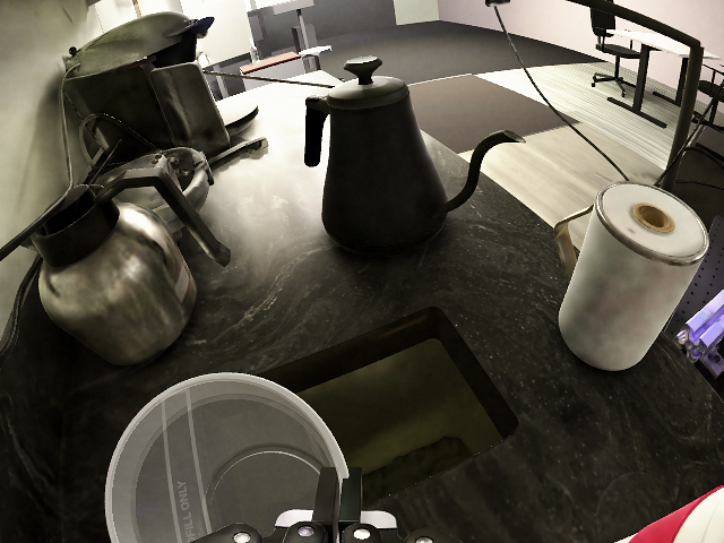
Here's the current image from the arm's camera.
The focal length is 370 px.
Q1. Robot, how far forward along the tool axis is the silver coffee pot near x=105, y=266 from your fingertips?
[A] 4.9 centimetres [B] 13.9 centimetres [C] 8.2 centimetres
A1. B

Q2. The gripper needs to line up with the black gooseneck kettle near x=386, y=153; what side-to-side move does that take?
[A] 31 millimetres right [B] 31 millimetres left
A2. A

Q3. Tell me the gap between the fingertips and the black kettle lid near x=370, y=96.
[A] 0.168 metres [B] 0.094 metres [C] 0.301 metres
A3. C

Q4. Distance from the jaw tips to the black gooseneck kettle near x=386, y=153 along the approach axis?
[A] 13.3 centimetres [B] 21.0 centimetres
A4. B

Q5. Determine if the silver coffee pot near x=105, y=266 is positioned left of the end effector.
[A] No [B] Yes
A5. B

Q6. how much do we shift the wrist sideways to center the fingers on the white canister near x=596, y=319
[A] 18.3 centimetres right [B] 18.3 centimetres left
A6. A

